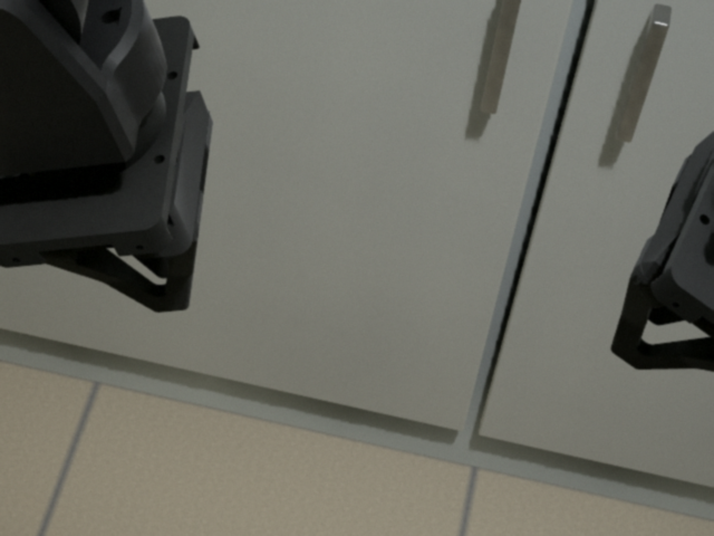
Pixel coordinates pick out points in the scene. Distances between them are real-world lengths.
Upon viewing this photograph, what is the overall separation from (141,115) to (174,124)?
28mm

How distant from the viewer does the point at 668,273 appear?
1.758ft

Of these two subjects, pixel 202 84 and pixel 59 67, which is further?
pixel 202 84

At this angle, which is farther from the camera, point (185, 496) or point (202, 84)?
point (185, 496)

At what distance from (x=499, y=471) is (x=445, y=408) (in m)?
0.14

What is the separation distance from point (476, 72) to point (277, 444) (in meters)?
0.59

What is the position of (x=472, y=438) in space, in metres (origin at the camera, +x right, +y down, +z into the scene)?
(0.115, 0.169, 1.587)

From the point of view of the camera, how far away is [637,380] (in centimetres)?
141.9

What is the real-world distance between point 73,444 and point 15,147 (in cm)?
112.0

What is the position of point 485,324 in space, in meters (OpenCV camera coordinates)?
(0.113, 0.050, 1.401)

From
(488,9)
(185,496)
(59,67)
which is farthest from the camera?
(185,496)

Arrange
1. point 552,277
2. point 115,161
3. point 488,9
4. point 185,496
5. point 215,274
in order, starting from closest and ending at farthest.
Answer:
point 115,161 < point 488,9 < point 552,277 < point 215,274 < point 185,496

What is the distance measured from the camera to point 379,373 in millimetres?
1497

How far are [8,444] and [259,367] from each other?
0.28 meters

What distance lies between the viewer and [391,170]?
4.149 ft

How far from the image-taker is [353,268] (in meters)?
1.38

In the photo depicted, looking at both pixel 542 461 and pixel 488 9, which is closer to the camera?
pixel 488 9

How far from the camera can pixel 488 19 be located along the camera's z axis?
3.662 feet

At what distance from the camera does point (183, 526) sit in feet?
5.13

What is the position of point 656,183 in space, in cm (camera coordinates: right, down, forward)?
(22.8, -6.4, 121.2)

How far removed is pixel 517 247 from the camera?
1.34 m

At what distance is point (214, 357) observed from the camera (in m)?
1.54

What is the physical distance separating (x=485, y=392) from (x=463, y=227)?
267mm
